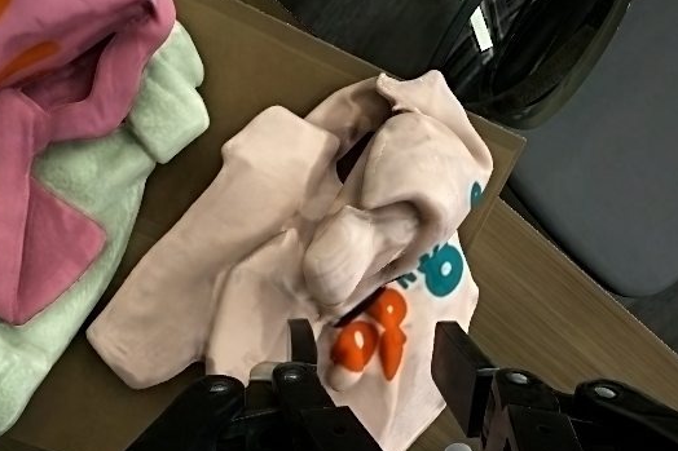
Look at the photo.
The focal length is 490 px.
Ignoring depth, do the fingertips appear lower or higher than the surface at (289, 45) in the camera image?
Lower.
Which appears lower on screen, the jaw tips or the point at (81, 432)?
The point at (81, 432).
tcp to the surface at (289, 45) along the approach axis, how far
158 mm.
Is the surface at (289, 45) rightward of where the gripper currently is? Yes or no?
No.
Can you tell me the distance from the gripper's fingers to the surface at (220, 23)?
217 mm.
